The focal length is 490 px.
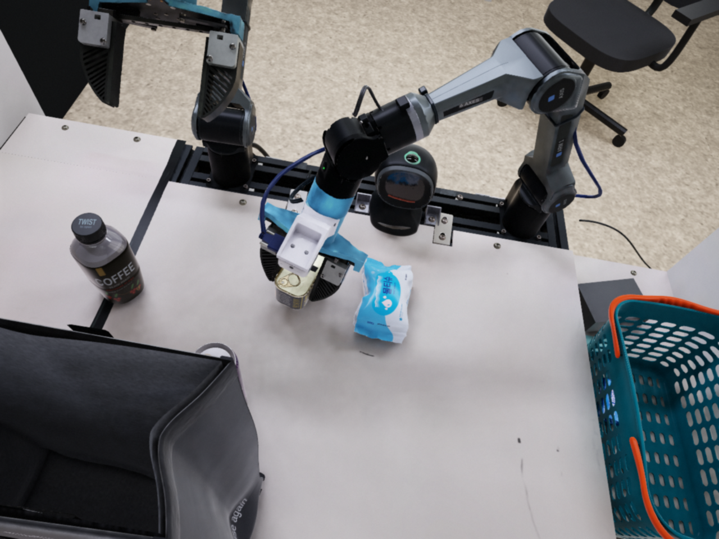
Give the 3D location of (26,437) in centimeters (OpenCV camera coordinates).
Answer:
(-40.1, 20.3, 58.7)

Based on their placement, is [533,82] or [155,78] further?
[155,78]

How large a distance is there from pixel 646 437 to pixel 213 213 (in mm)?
887

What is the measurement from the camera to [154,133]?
2068mm

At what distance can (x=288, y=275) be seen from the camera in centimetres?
73.6

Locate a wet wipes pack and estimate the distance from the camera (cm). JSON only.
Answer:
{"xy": [390, 291], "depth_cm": 76.0}

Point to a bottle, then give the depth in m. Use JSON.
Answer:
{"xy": [121, 277], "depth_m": 0.702}

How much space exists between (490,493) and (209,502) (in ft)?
1.38

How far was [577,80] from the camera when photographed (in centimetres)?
58.2

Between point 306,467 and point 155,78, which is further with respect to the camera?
point 155,78

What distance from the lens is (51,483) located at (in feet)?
2.01

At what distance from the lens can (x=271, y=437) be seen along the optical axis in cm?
67.7

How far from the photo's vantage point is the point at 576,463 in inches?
27.79

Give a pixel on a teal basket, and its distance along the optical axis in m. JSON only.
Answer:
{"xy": [621, 438], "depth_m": 0.725}

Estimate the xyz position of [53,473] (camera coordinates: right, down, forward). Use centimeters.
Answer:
(-39.0, 25.9, 62.0)

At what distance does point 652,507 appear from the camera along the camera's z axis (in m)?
0.63

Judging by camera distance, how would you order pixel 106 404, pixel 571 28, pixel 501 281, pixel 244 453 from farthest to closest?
pixel 571 28 > pixel 501 281 > pixel 244 453 > pixel 106 404

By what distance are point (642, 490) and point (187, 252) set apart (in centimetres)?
75.8

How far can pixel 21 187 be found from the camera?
85.9 centimetres

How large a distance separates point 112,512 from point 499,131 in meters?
2.21
